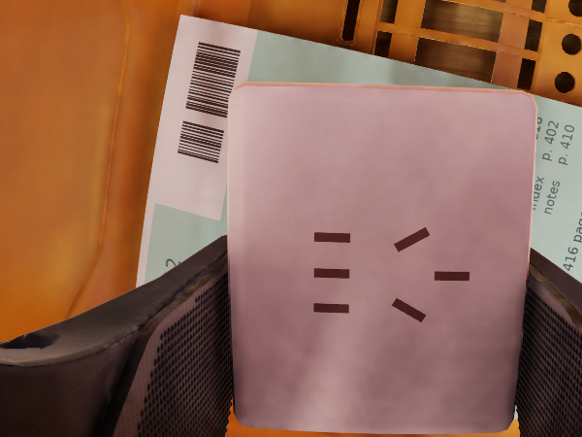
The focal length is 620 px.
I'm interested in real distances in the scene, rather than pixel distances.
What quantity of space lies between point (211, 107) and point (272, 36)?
36 millimetres

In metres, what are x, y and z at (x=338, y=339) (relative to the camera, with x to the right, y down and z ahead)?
(0.009, 0.024, 0.121)

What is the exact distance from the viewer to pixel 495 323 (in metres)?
0.116

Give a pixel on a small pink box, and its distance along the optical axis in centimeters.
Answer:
(335,210), 11.6 centimeters

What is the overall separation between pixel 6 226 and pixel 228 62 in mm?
103

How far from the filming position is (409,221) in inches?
4.53

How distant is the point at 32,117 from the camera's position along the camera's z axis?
184 millimetres

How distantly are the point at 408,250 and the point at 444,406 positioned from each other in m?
0.034

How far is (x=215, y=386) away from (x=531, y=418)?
0.064 meters

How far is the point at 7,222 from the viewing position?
185mm

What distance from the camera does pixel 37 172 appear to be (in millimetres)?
194

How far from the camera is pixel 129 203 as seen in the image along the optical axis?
0.256 metres

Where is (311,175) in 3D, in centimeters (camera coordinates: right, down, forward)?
(0.4, -0.8, 11.6)

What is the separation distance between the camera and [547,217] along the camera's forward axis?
21.9 centimetres

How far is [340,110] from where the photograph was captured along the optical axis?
11.3 cm
